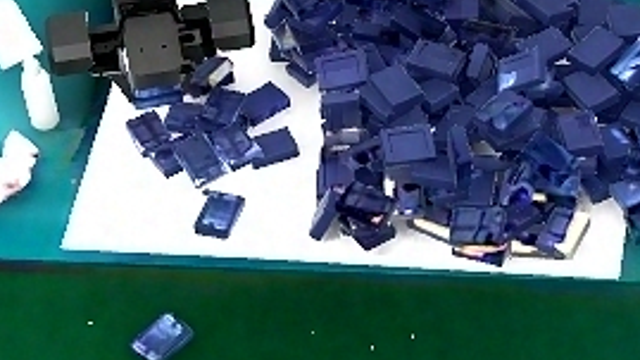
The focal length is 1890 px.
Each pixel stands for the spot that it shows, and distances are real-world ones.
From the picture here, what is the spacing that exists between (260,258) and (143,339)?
5.37 inches

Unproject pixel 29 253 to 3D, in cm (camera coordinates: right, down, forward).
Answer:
(-26.7, 6.8, 173.3)

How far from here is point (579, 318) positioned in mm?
1638

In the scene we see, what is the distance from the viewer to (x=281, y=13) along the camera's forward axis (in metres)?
1.833

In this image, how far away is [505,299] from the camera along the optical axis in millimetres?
1659

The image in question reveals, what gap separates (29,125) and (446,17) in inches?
16.56

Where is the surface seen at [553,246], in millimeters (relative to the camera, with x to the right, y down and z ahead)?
(204, 58, 1651)

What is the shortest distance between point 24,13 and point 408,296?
0.561 metres

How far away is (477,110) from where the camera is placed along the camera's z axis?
174.8cm

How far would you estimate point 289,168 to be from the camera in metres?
1.779

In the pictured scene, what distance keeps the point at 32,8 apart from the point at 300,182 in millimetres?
395

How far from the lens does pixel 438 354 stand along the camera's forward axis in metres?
1.623

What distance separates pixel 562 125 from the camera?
1718 millimetres

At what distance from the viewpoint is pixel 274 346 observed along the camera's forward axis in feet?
5.390

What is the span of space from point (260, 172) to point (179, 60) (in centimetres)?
18.1

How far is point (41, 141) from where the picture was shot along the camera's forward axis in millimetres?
1834

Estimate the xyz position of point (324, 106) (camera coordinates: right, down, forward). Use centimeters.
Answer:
(0.4, -6.8, 173.4)
